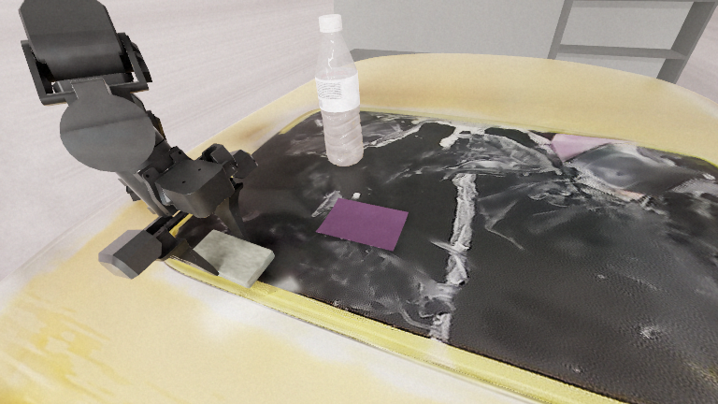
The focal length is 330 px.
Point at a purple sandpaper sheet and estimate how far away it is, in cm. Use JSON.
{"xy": [355, 220], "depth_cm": 45.3}
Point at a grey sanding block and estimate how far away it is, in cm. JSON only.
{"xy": [248, 267], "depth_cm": 38.9}
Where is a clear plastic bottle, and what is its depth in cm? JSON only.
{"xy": [333, 64], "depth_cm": 45.9}
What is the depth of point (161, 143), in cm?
33.2
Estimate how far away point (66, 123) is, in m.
0.228
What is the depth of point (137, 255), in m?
0.305
